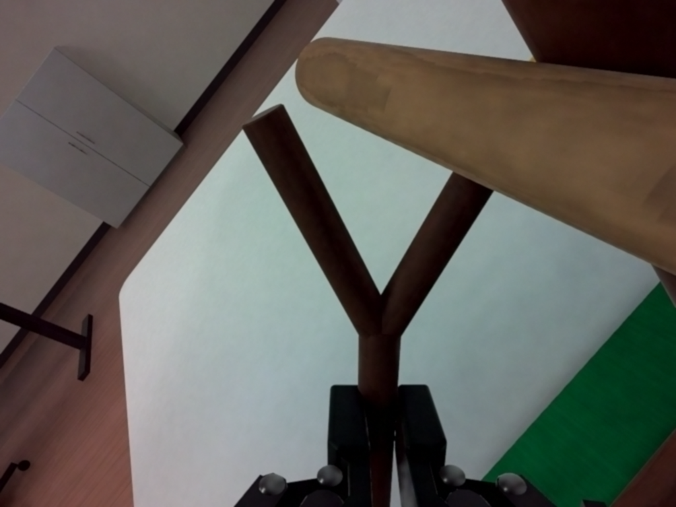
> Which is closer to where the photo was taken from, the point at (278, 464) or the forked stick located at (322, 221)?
the forked stick located at (322, 221)
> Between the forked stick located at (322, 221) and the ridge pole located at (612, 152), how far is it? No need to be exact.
5cm
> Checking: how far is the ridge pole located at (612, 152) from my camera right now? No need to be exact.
3cm
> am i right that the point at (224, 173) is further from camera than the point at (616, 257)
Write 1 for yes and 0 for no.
1
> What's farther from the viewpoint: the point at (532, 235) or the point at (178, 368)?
the point at (178, 368)
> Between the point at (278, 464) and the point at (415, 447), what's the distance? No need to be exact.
19cm
